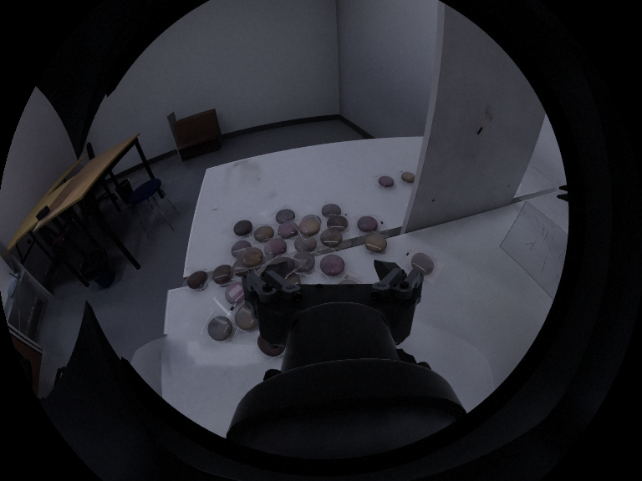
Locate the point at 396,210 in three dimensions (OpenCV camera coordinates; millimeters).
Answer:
(187, -75, 528)

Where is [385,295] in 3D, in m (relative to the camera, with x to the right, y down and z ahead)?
(0.036, 0.031, 0.120)

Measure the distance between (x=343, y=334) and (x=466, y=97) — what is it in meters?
0.408

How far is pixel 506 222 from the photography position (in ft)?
1.624

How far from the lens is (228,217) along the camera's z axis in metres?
0.536

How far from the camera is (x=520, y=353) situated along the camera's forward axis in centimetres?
26.0

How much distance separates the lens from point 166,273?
4.190 ft

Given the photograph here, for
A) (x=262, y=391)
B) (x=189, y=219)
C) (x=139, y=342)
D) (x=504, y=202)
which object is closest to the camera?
(x=262, y=391)

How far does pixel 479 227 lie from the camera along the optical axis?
1.590 feet

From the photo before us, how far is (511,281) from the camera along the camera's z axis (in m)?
0.369

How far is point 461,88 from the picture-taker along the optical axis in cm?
25.1

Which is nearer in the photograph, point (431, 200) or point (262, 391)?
point (262, 391)

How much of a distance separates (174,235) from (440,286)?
182.3 centimetres

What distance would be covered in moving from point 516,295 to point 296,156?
0.764 metres

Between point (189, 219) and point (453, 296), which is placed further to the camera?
point (189, 219)

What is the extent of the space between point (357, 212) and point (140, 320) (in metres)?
1.433

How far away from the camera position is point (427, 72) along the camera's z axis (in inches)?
49.09
